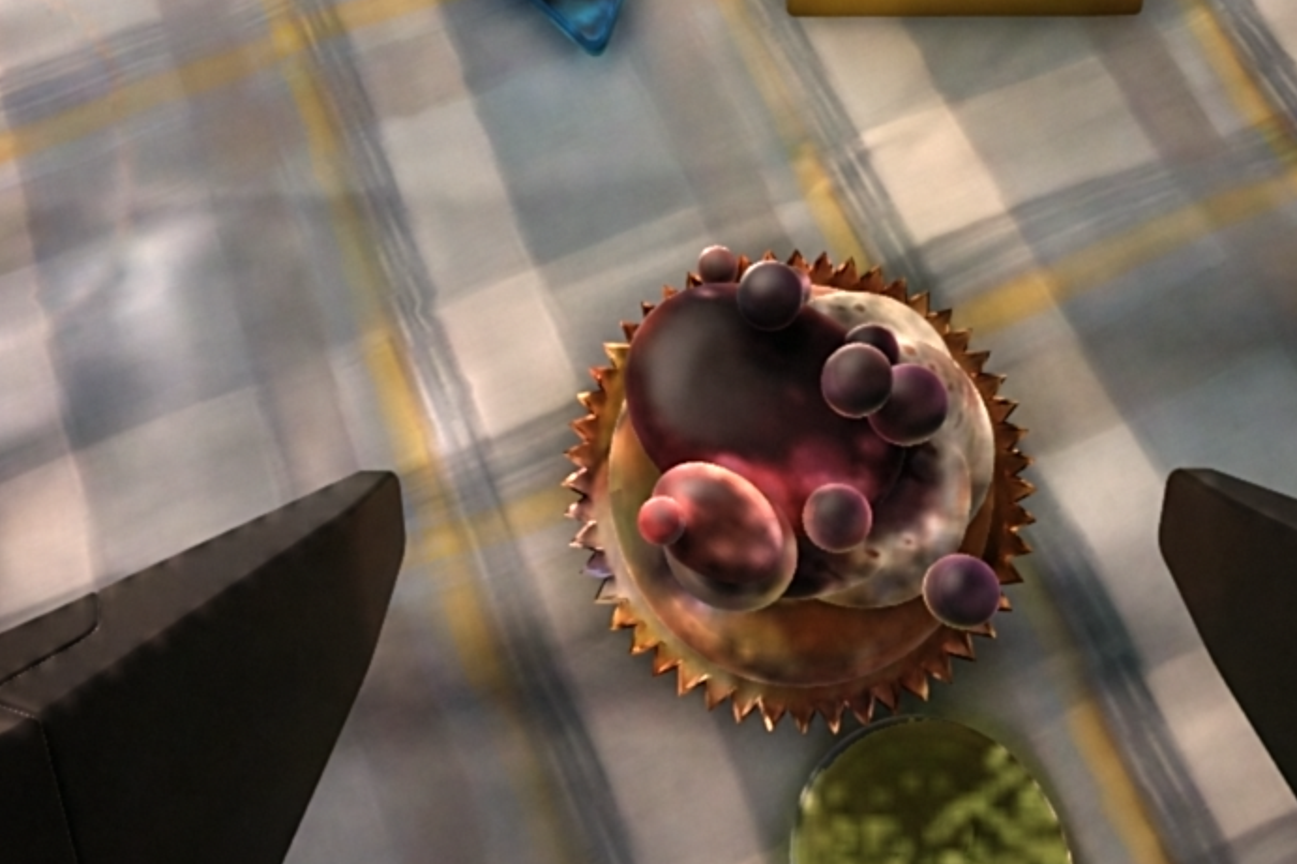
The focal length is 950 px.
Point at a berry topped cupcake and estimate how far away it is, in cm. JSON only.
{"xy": [720, 435], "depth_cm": 11.1}
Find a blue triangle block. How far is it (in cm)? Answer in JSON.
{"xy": [600, 14], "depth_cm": 19.1}
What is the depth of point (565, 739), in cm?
15.6
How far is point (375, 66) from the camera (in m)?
0.194
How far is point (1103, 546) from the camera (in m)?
0.163
